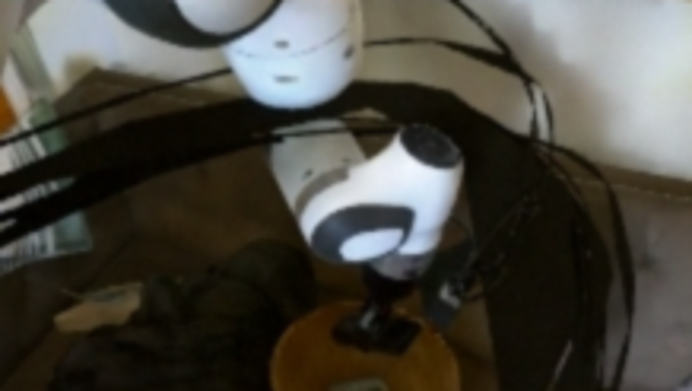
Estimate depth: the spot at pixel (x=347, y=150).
About 74.5cm from the camera.

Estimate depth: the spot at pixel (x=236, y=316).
About 108.4cm from the camera.

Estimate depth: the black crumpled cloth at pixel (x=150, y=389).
About 101.3cm from the camera.

